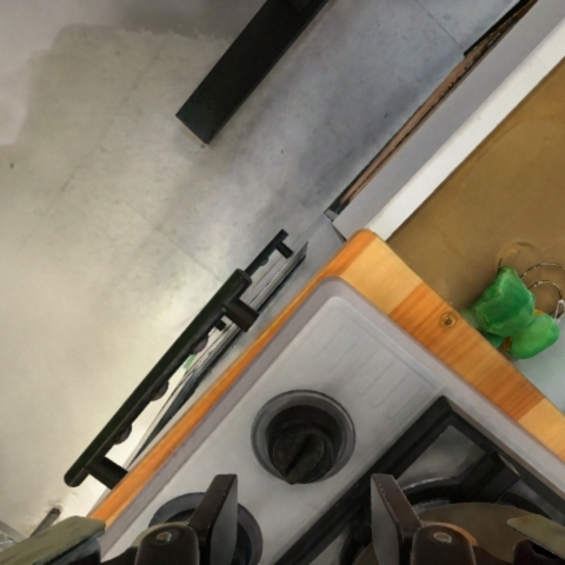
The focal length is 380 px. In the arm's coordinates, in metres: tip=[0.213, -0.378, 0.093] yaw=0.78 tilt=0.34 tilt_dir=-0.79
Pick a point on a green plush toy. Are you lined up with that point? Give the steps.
Green plush toy: pixel (499, 304)
Where the gripper would land: (304, 415)
Offset right in the image ≈ 0.128 m
Offset up in the image ≈ 0.027 m
Image right, in the arm's axes = (cos(yaw), sin(yaw)) = (cos(0.78), sin(0.78)) = (0.711, 0.703)
Image up, in the arm's axes = (-sin(yaw), cos(yaw)) = (-0.703, 0.711)
Move = offset right * image right + offset up * image up = 0.128 * (0.711, 0.703) + 0.027 * (-0.703, 0.711) = (0.072, 0.109) m
Target = tip + move = (0.213, -0.378) + (0.072, 0.109) = (0.285, -0.269) m
Length of the move = sqrt(0.072^2 + 0.109^2) = 0.131 m
Lined up (within 0.02 m)? 0.131 >= 0.02, so no
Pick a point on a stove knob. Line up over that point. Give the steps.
Stove knob: pixel (304, 429)
Where the gripper would land: (304, 415)
Offset right in the image ≈ -0.001 m
Offset up in the image ≈ -0.004 m
Image right, in the arm's axes = (cos(yaw), sin(yaw)) = (cos(0.78), sin(0.78)) = (0.711, 0.703)
Image up, in the arm's axes = (-sin(yaw), cos(yaw)) = (-0.703, 0.711)
Move = offset right * image right + offset up * image up = -0.001 * (0.711, 0.703) + (-0.004) * (-0.703, 0.711) = (0.002, -0.004) m
Target = tip + move = (0.213, -0.378) + (0.002, -0.004) = (0.215, -0.382) m
Length of the move = sqrt(0.002^2 + (-0.004)^2) = 0.004 m
Lined up before the move (within 0.02 m)? 0.004 < 0.02, so yes
